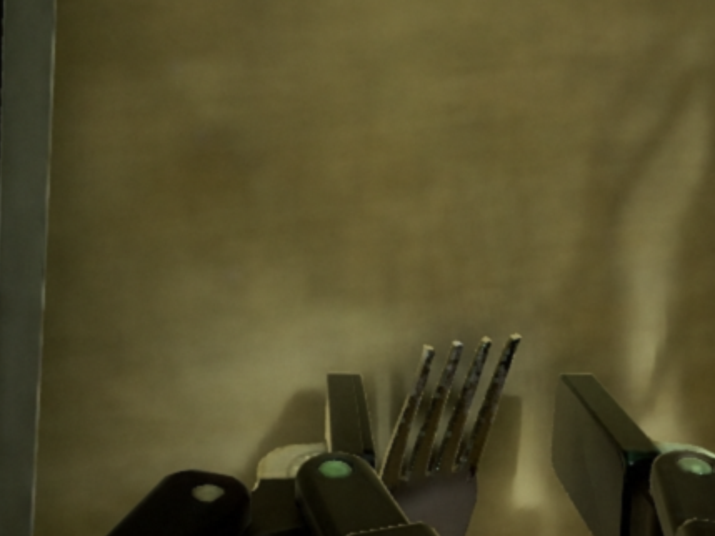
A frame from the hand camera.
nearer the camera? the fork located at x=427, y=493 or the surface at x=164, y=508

the surface at x=164, y=508

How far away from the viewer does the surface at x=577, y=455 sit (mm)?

about 154 millimetres

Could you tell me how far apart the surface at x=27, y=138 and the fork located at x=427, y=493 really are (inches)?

about 4.6 inches

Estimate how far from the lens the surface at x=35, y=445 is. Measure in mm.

about 126 millimetres

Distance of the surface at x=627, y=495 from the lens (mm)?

about 131 millimetres

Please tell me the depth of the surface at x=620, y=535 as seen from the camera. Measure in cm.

about 13.3 centimetres

